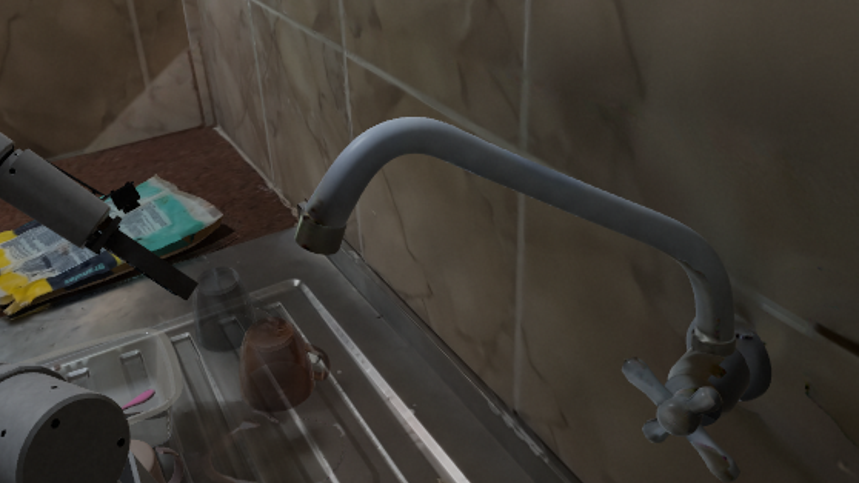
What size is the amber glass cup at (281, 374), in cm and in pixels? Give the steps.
Physical size ≈ 10.1 cm
Edges: (244, 337), (306, 398)
Size in pixels = √((306 - 244)² + (398 - 337)²) = 87 px
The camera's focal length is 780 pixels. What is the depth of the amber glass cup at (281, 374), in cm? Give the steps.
Depth = focal length · physical size / size in pixels = 780 · 10.1 / 87 = 90.6 cm
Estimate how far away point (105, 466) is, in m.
0.38
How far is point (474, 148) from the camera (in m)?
0.40
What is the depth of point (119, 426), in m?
0.39
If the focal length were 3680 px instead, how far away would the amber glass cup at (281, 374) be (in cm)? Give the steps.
Depth = focal length · physical size / size in pixels = 3680 · 10.1 / 87 = 427.2 cm
